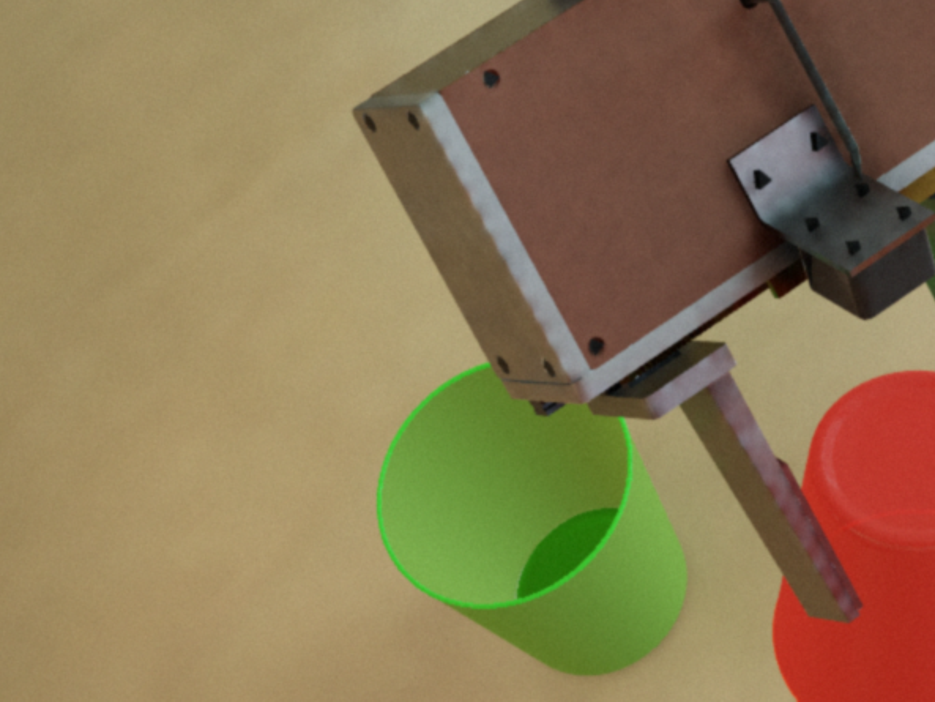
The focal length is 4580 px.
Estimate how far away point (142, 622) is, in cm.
139.2
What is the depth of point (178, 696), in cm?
137.6
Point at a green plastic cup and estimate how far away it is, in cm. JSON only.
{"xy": [604, 575], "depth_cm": 127.0}
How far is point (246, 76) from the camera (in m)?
1.472
